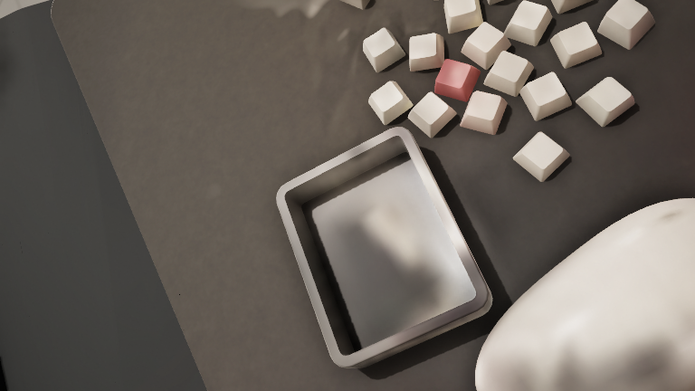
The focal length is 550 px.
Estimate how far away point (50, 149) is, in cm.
37.0
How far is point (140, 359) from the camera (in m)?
0.30
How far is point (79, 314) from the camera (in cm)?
32.2
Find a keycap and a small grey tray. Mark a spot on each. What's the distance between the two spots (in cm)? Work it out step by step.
Keycap: at (432, 116), depth ≈ 27.1 cm
Small grey tray: at (357, 228), depth ≈ 27.5 cm
Difference across the image ≈ 6.7 cm
Depth difference = 27.5 - 27.1 = 0.4 cm
Total distance = √(difference across the image² + depth difference²) = √(6.7² + 0.4²) = 6.7 cm
